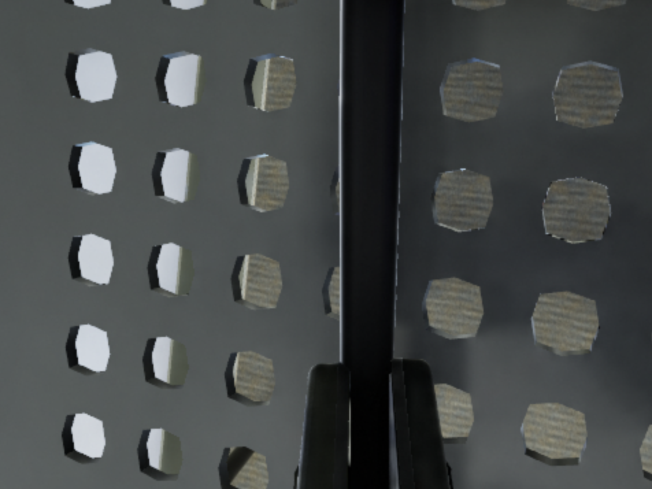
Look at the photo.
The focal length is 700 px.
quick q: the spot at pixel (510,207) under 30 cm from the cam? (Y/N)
Y
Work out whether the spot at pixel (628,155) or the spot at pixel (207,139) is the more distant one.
The spot at pixel (207,139) is further.
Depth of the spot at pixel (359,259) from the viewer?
Maybe 10.3 cm.
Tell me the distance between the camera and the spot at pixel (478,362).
It's 14.2 cm away.
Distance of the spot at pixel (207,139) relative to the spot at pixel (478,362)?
It's about 7.7 cm.
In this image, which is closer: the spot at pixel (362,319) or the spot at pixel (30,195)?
It looks like the spot at pixel (362,319) is nearer.
